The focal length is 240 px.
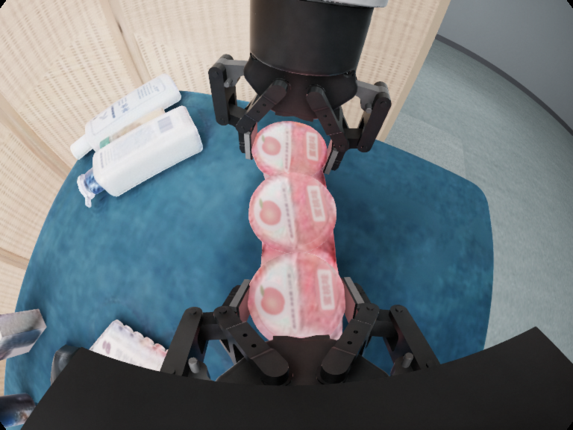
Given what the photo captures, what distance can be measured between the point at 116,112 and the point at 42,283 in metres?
0.300

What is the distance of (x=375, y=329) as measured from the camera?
0.136 metres

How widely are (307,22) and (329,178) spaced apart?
224 mm

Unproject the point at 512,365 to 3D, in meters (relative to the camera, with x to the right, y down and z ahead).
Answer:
(0.038, 0.025, 0.022)

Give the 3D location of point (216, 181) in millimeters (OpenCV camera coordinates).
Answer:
(-90, -44, 302)

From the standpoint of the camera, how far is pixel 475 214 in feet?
0.965

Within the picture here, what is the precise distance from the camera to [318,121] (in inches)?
13.66

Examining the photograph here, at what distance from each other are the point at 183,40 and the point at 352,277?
0.923 m

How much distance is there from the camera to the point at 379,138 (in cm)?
101.7

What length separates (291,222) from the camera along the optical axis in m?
0.195

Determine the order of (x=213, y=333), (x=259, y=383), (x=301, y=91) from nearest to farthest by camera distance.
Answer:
(x=259, y=383), (x=213, y=333), (x=301, y=91)

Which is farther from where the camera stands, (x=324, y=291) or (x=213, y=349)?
(x=213, y=349)

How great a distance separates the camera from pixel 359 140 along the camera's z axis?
19.1 centimetres

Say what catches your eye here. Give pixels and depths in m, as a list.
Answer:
- white bottle (148,142): 0.257 m

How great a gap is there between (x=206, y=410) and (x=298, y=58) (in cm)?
14.3

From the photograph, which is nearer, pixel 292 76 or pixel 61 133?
pixel 292 76

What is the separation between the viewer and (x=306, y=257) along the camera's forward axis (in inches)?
7.06

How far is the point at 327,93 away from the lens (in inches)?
6.20
